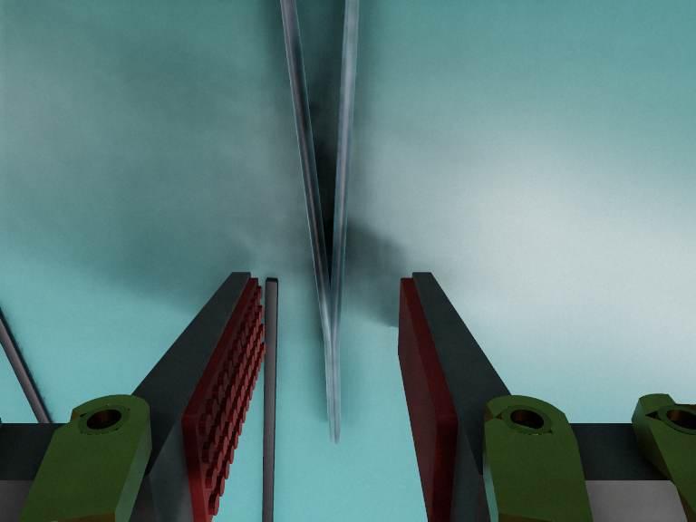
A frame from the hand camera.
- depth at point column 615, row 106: 123 millimeters
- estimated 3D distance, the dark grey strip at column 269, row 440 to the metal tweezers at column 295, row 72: 103 millimeters
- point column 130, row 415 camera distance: 66 millimeters
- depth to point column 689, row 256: 136 millimeters
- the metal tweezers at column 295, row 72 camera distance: 110 millimeters
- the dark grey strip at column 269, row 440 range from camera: 153 millimeters
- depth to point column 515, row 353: 146 millimeters
